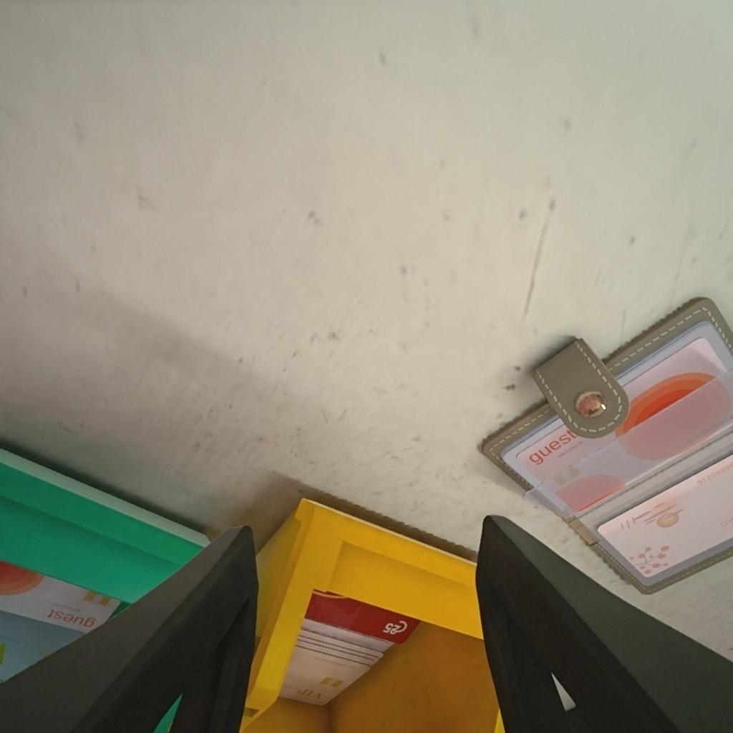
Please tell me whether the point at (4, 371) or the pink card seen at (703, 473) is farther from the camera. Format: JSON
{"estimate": "pink card seen at (703, 473)"}
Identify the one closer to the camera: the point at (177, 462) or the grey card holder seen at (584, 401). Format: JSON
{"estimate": "grey card holder seen at (584, 401)"}
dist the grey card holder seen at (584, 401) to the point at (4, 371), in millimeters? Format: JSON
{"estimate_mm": 208}
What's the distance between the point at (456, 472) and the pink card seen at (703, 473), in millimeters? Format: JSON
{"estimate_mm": 114}
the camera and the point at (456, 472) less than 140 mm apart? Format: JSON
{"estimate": false}
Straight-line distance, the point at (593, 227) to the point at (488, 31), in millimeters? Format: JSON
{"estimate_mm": 69}
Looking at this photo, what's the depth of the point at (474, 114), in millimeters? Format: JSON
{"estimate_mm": 147}
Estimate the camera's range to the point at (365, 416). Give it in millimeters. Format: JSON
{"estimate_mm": 209}
